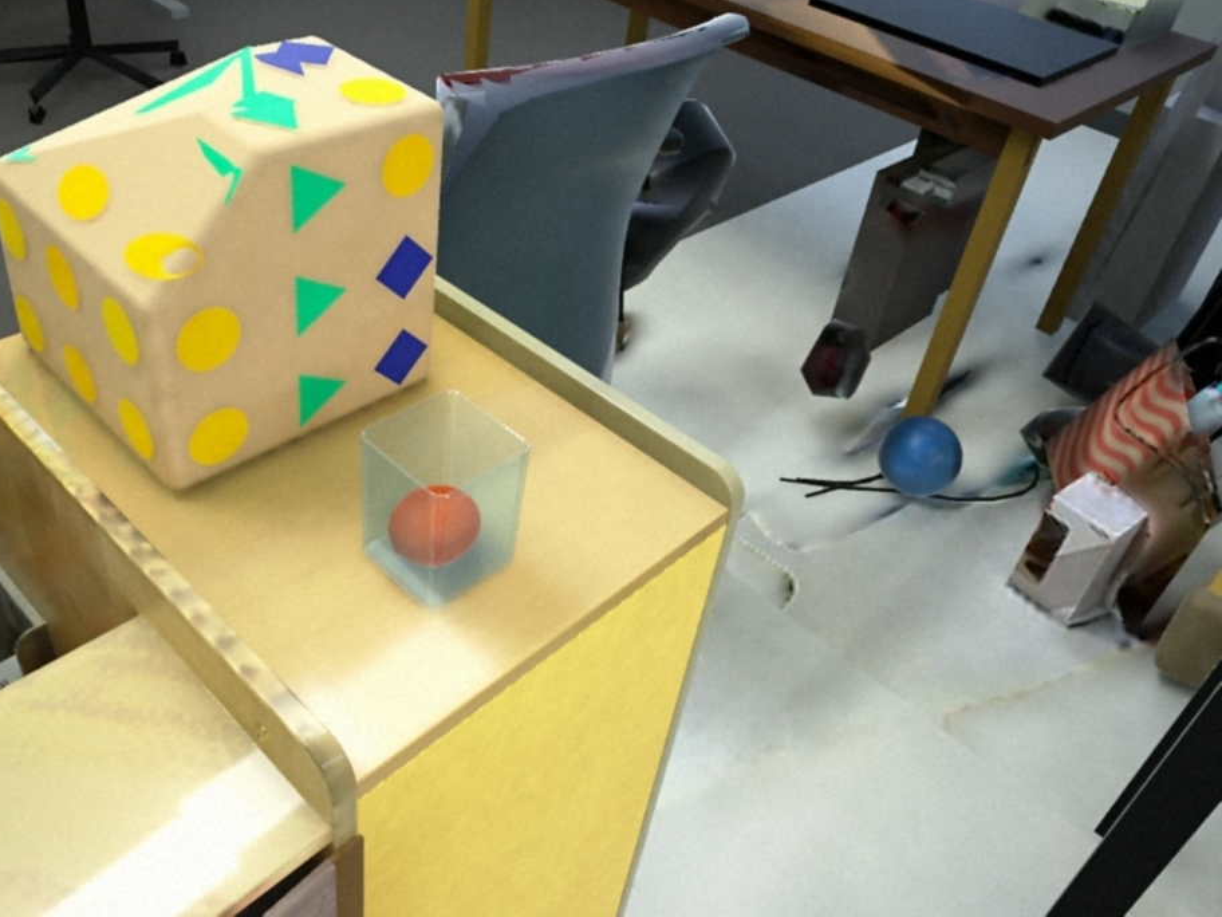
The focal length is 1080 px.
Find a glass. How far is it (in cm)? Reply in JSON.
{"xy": [473, 452], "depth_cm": 54.0}
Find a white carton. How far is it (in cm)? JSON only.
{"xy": [1106, 530], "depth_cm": 183.5}
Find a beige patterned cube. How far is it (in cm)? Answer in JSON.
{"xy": [212, 208], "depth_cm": 49.4}
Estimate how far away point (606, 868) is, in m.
0.78
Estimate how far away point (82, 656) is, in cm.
50.3
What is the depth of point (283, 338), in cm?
55.8
